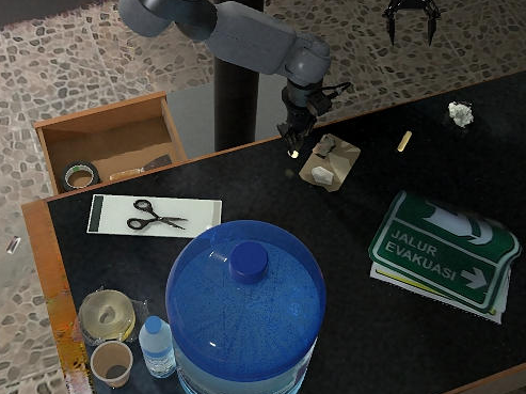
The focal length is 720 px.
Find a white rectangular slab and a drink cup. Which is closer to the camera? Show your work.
White rectangular slab: pixel (104, 217), depth ≈ 164.4 cm
Drink cup: pixel (117, 367), depth ≈ 137.2 cm
Compare the depths: 137.2 < 164.4
Answer: drink cup
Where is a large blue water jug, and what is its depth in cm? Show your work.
Location: (263, 274)
Edge pixels: (165, 294), (314, 344)
Apparent size = √((314 - 165)² + (344 - 294)²) = 157 px
True size ≈ 25.1 cm
Distance = focal length · true size / apparent size = 720 · 25.1 / 157 = 115.1 cm
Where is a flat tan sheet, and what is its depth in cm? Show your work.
Location: (340, 154)
Edge pixels: (312, 152), (347, 173)
Apparent size = √((347 - 312)² + (173 - 152)²) = 41 px
True size ≈ 10.0 cm
Distance = focal length · true size / apparent size = 720 · 10.0 / 41 = 175.6 cm
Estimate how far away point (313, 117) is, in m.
1.624
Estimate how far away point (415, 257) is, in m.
1.635
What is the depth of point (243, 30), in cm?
130.0
